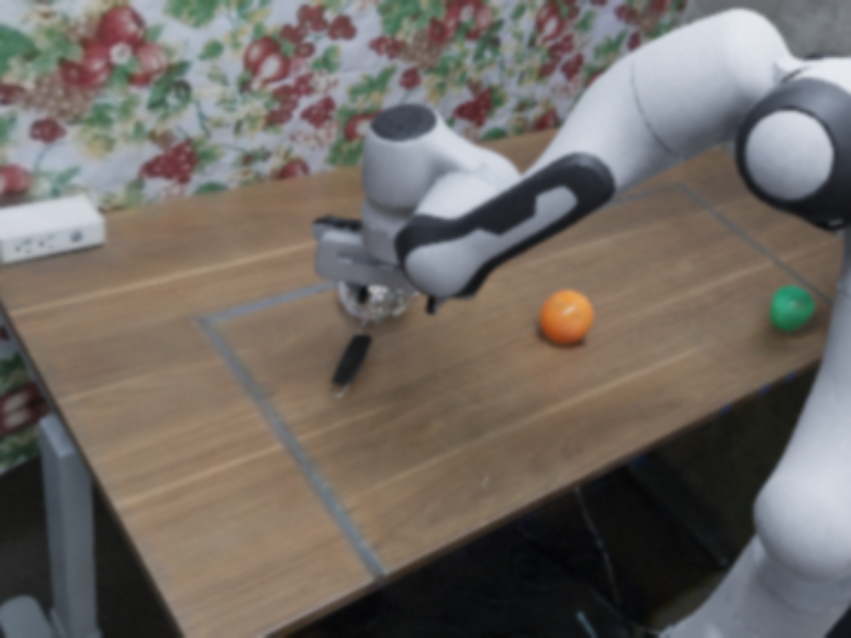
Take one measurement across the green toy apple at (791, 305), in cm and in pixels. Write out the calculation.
True span ≈ 7.9 cm
Endpoints: (780, 329), (801, 288)
Span in the image = √((801 − 780)² + (329 − 288)²) = 46 px
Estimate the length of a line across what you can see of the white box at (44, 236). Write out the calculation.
True span ≈ 8.4 cm
Endpoints: (38, 201), (48, 259)
Span in the image = √((48 − 38)² + (259 − 201)²) = 59 px
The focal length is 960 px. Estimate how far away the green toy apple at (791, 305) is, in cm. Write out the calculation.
Distance = focal length × true span / span in the image = 960 × 7.9 / 46 = 164.9 cm
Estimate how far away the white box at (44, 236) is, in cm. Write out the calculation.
Distance = focal length × true span / span in the image = 960 × 8.4 / 59 = 136.7 cm
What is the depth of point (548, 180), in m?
0.865
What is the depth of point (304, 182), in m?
1.623
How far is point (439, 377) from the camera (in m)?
1.349
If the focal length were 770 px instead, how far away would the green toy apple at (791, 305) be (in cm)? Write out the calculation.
Distance = focal length × true span / span in the image = 770 × 7.9 / 46 = 132.2 cm
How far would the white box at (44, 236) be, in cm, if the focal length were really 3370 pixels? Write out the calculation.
Distance = focal length × true span / span in the image = 3370 × 8.4 / 59 = 479.8 cm
